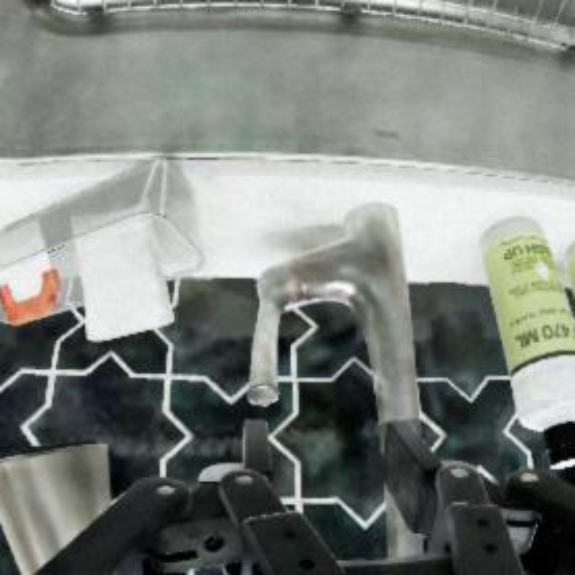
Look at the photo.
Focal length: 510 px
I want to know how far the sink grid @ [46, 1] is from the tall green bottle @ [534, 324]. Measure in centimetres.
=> 54.4cm.
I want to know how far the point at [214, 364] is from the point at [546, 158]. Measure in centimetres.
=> 35.2cm.
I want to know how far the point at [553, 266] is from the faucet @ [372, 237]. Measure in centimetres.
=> 15.7cm.
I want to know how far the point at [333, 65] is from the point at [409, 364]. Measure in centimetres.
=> 28.0cm.
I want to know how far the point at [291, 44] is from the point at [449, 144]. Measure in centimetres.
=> 17.9cm.
